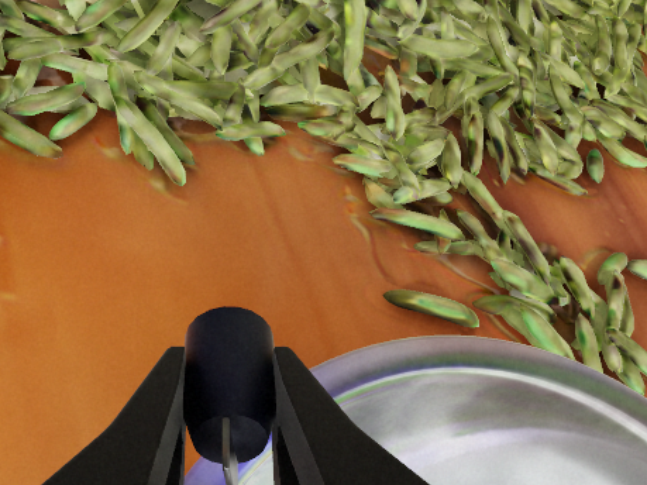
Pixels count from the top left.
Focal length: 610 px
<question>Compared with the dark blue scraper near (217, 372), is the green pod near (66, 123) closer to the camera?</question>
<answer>No</answer>
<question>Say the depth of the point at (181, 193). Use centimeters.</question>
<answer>29.4 centimeters</answer>
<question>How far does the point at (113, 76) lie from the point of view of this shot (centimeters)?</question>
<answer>29.3 centimeters</answer>
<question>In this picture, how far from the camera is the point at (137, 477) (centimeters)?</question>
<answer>6.4 centimeters</answer>
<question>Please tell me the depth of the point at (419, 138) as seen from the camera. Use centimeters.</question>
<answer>34.9 centimeters</answer>
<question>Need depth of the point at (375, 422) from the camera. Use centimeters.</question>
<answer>22.8 centimeters</answer>
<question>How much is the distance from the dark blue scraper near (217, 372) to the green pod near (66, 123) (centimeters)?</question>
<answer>22.4 centimeters</answer>
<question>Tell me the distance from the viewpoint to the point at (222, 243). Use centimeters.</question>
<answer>28.8 centimeters</answer>
